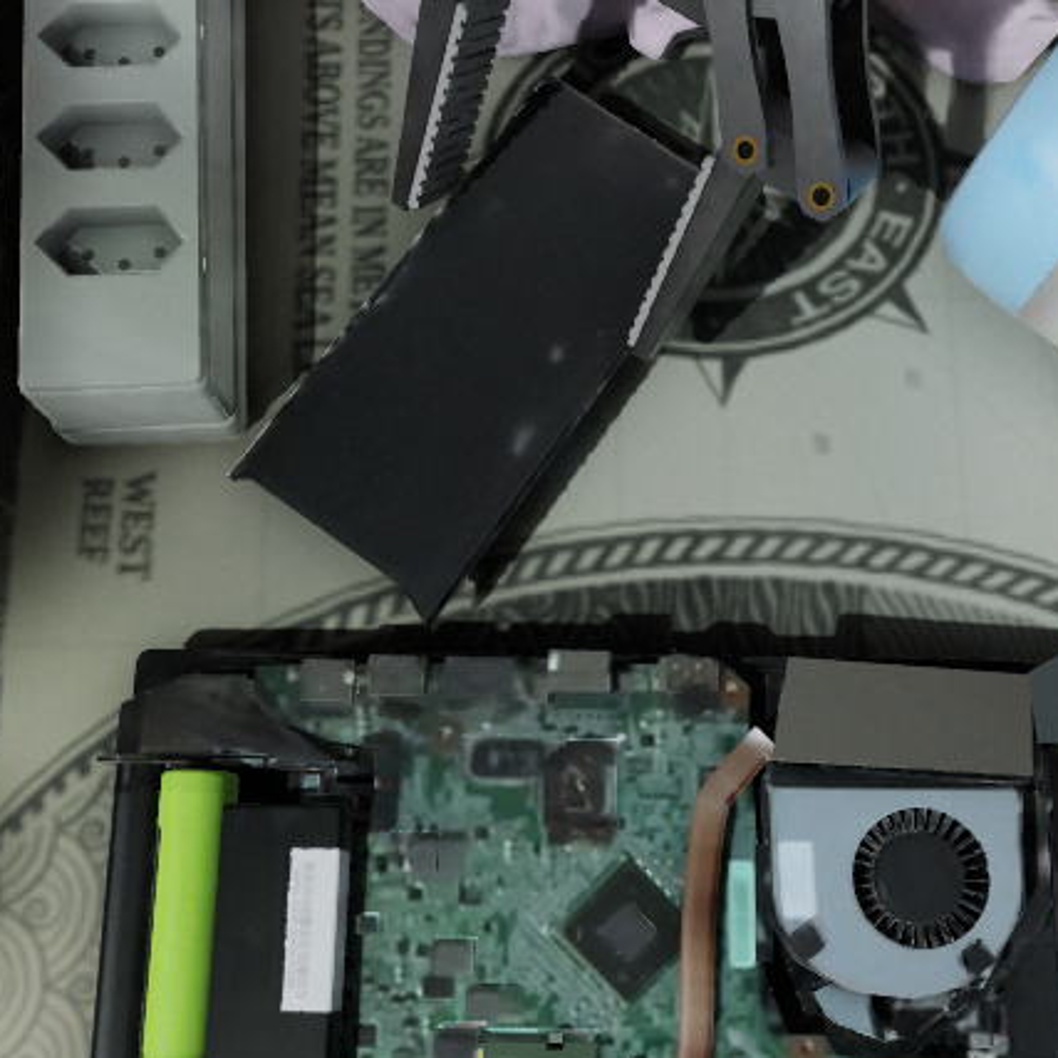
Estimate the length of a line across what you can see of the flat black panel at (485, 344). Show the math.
Actual size ≈ 14.6 cm
Edges: (337, 540), (645, 134)
Apparent size = √((645 − 337)² + (540 − 134)²) = 510 px
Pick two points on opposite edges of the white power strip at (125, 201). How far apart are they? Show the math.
Actual size ≈ 5.9 cm
Edges: (22, 201), (244, 201)
Apparent size = 244 − 22 = 222 px
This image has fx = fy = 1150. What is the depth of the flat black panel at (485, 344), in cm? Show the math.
Depth = focal length × actual size / apparent size = 1150 × 14.6 / 510 = 32.9 cm
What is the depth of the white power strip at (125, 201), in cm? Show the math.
Depth = focal length × actual size / apparent size = 1150 × 5.9 / 222 = 30.6 cm
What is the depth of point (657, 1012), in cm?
28.1
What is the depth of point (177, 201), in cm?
30.3
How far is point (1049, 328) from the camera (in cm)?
31.0
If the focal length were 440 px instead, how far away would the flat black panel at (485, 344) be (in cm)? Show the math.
Depth = focal length × actual size / apparent size = 440 × 14.6 / 510 = 12.6 cm
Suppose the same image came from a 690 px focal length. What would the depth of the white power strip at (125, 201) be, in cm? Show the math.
Depth = focal length × actual size / apparent size = 690 × 5.9 / 222 = 18.3 cm
